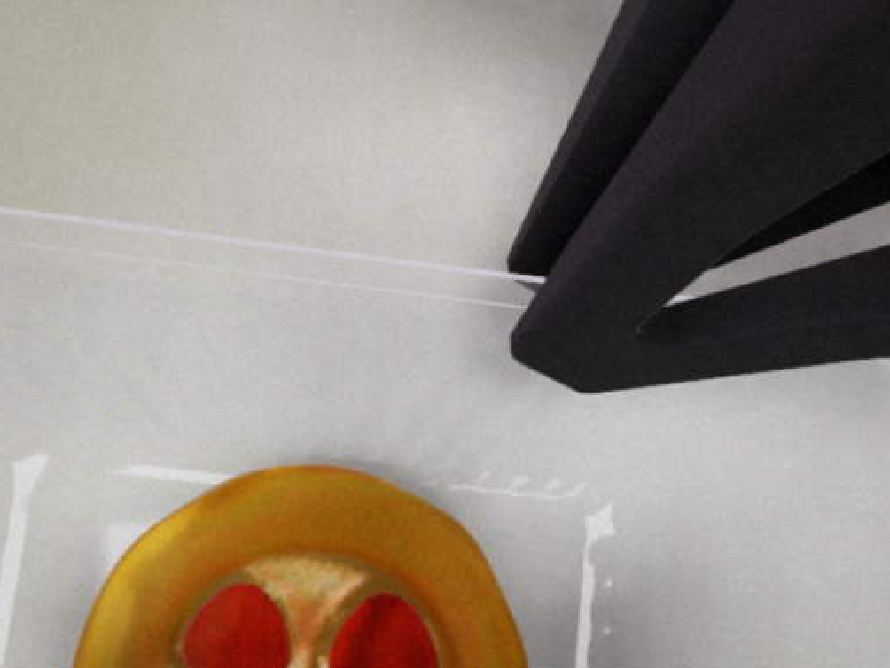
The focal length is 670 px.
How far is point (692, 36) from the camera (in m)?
0.063
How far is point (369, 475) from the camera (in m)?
0.113
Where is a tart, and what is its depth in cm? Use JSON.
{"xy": [284, 660], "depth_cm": 10.3}
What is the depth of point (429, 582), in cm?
10.7
